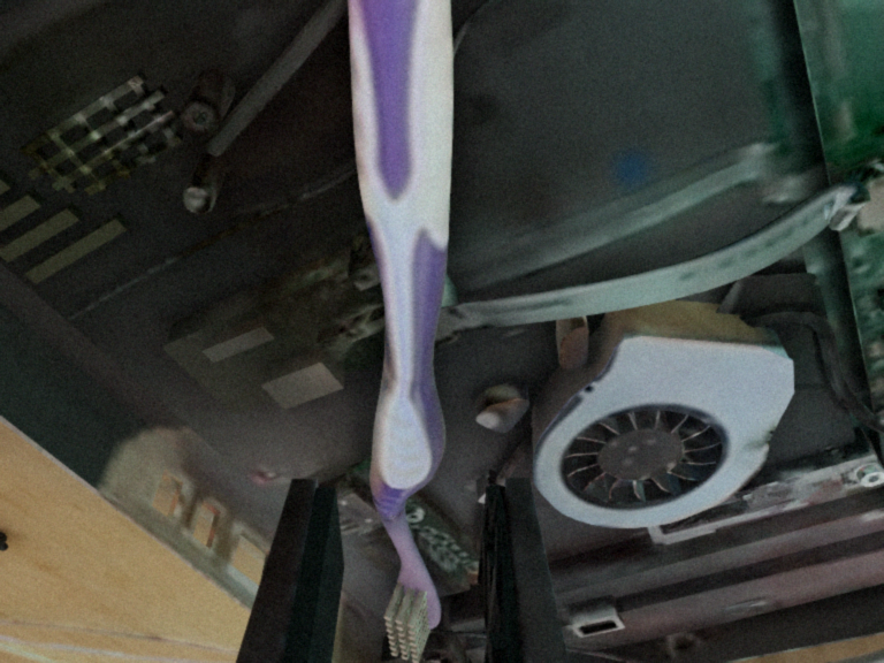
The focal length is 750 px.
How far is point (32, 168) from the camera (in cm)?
11.7
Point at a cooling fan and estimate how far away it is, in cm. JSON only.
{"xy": [615, 434], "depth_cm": 14.6}
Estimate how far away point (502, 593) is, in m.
0.098
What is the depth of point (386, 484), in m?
0.149
